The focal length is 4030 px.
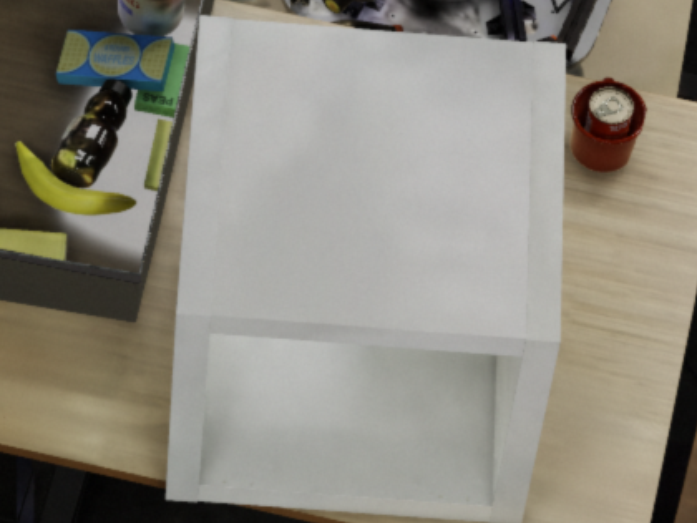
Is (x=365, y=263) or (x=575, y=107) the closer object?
(x=365, y=263)

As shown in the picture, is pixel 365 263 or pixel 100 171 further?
pixel 100 171

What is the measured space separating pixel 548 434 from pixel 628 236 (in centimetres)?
29.6

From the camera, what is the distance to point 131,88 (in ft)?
16.025

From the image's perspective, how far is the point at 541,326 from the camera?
4288 millimetres

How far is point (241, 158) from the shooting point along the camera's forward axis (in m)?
4.375

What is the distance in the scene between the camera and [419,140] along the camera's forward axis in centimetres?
440.4

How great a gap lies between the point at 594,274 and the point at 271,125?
0.586 metres

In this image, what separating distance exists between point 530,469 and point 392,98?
448 mm

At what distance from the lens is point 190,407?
443.3 centimetres

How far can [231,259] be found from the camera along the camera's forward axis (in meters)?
4.306

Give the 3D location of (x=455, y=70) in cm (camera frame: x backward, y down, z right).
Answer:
(-445.6, -21.1, 11.8)

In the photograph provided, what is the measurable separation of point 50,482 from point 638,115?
4.192 ft

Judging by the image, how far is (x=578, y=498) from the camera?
15.265 feet

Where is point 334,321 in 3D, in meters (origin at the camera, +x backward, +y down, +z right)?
(-4.274, 0.063, -0.015)

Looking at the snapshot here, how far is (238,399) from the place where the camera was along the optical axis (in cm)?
464.6
